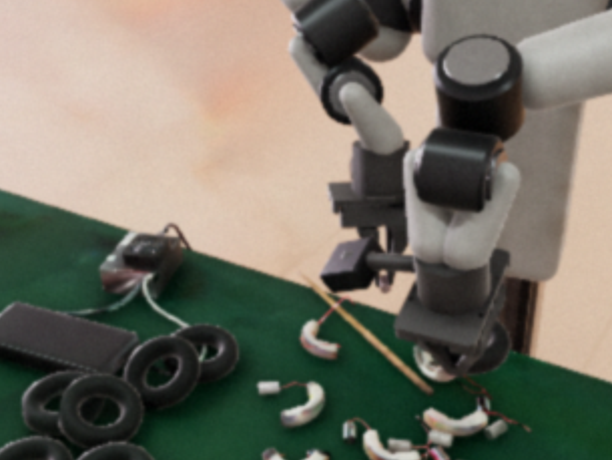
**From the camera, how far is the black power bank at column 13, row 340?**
860 millimetres

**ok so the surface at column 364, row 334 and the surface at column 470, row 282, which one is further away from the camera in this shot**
the surface at column 364, row 334

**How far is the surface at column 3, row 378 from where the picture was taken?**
846 millimetres

